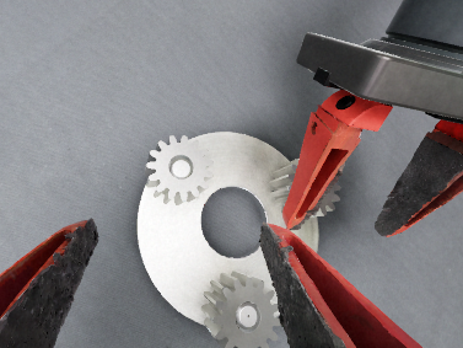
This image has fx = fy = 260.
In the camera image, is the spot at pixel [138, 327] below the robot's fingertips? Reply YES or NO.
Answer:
YES.
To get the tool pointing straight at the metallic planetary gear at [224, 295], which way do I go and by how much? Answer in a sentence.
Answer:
Aiming the tool tip at the metallic planetary gear at [224, 295] without moving forward requires 0.022 m right and 0.060 m down.
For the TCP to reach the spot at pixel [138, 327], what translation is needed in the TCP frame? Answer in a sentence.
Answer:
To touch the spot at pixel [138, 327], the robot must shift its gripper 0.031 m left, 0.090 m down and 0.041 m forward.
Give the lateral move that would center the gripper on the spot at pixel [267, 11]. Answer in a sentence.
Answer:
Measured left/right from the fingertips, the spot at pixel [267, 11] sits 0.077 m right.
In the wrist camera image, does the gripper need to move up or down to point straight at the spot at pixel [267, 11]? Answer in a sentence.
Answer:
To line up on the spot at pixel [267, 11], the camera view shows the gripper should go up.
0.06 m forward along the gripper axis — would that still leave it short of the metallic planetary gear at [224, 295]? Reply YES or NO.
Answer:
NO
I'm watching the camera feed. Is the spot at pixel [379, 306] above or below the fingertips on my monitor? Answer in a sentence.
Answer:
In the frame, the spot at pixel [379, 306] is below the fingertips.
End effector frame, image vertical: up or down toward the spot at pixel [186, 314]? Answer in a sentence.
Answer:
The gripper, to aim squarely at the spot at pixel [186, 314], must move in the image down.
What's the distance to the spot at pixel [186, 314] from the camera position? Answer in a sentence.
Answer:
Measured from the camera, the spot at pixel [186, 314] is 0.163 m away.
